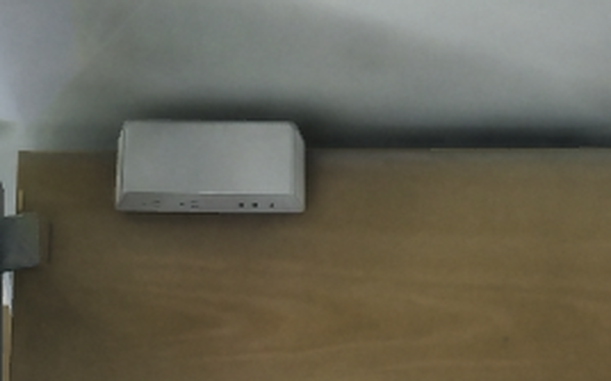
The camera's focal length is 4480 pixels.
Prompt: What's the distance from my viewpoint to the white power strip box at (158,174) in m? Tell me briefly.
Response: 4.49 meters, roughly.

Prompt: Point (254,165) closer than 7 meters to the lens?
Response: yes

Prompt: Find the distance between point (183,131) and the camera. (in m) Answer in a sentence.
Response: The camera is 4.51 meters from point (183,131).

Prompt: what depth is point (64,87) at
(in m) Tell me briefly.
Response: About 4.49 meters from the camera.

